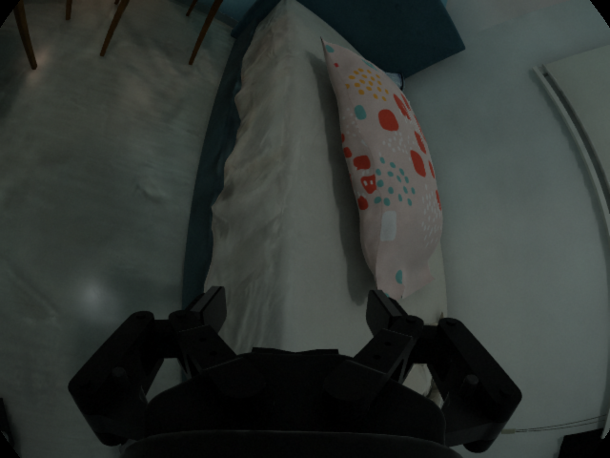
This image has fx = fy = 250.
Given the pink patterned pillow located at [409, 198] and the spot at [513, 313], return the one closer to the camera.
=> the pink patterned pillow located at [409, 198]
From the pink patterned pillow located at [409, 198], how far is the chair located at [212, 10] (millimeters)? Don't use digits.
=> eight hundred seventy-eight millimetres
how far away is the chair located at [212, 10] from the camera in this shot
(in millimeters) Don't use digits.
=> five hundred ninety-six millimetres
